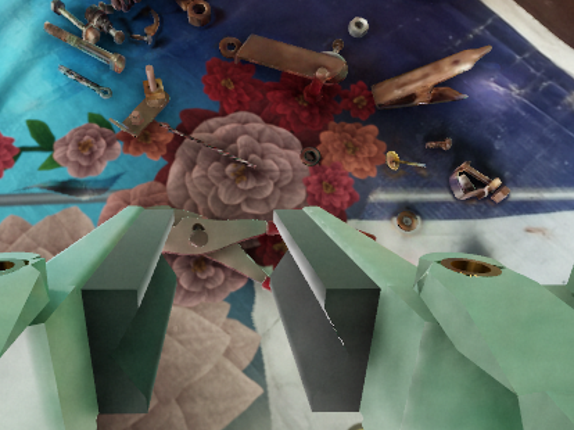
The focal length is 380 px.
Operator: please estimate depth for the spot at (194, 169)
(A) 84.6 centimeters
(B) 150.8 centimeters
(C) 26.6 centimeters
(D) 47.5 centimeters
Robot: (C) 26.6 centimeters
Operator: Depth estimate for the rusty metal scrap @ (413, 93), please.
(A) 31.3 centimeters
(B) 58.1 centimeters
(C) 201.0 centimeters
(D) 108.1 centimeters
Robot: (A) 31.3 centimeters
Operator: the depth at the rusty metal hardware @ (462, 185)?
(A) 65.7 centimeters
(B) 29.9 centimeters
Robot: (B) 29.9 centimeters
Operator: Camera-wise, the spot at (336, 275) or the spot at (42, 89), which is closer?
(A) the spot at (42, 89)
(B) the spot at (336, 275)
Robot: (B) the spot at (336, 275)
Operator: closer to camera: the spot at (444, 357) or the spot at (449, 31)?
(A) the spot at (444, 357)
(B) the spot at (449, 31)
Robot: (A) the spot at (444, 357)
Operator: Work out how far the spot at (449, 118) is from the camera's viewpoint.
(A) 107.2 centimeters
(B) 59.1 centimeters
(C) 194.2 centimeters
(D) 32.6 centimeters
Robot: (D) 32.6 centimeters
